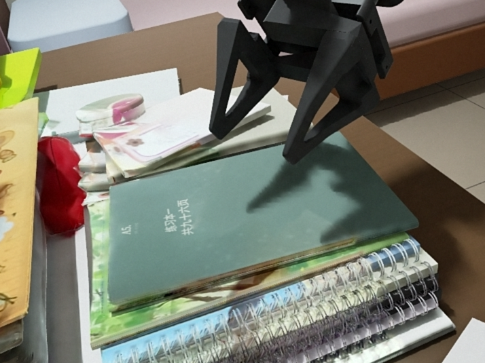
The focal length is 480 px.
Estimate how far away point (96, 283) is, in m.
0.319
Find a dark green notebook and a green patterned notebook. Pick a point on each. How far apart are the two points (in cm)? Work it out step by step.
Dark green notebook: pixel (177, 225), depth ≈ 34.8 cm
Green patterned notebook: pixel (131, 323), depth ≈ 28.6 cm
Gap in the image plane ≈ 5.5 cm
Depth gap = 34.8 − 28.6 = 6.2 cm
Straight-line distance = √(gap in the image plane² + depth gap²) = √(5.5² + 6.2²) = 8.3 cm
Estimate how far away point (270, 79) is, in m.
0.365
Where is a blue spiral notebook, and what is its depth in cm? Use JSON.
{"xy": [121, 358], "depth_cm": 27.2}
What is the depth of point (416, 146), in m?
1.783
